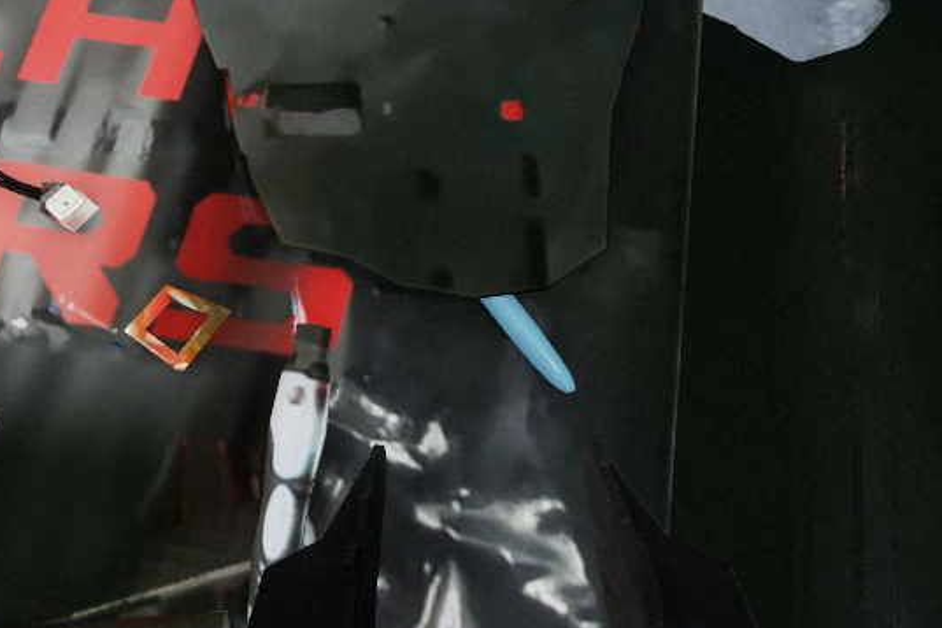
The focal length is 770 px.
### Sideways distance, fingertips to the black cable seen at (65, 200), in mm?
left by 131

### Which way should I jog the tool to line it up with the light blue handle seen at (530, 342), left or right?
right

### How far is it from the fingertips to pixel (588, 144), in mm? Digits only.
142

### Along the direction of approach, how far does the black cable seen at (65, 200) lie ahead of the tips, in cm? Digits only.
12.5

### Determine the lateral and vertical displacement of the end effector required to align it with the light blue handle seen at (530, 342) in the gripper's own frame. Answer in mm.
right by 17; down by 32

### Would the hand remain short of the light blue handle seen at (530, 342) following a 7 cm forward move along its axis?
yep

